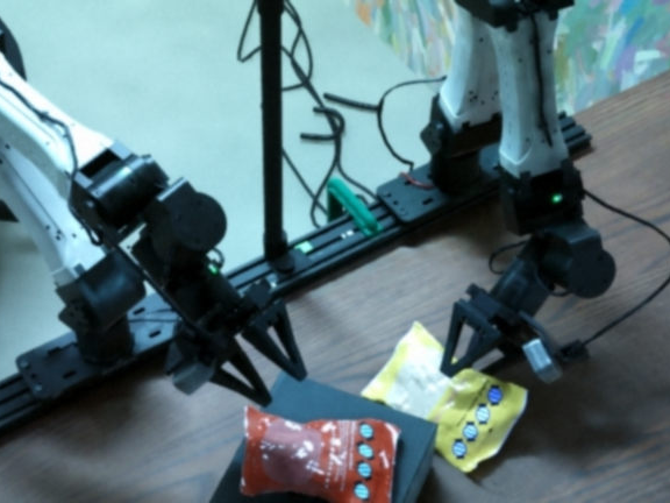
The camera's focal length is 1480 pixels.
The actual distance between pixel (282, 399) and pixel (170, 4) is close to 1.87 meters.
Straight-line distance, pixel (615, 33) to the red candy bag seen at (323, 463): 1.20 meters.
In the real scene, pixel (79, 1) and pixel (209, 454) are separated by 1.88 meters, point to point.
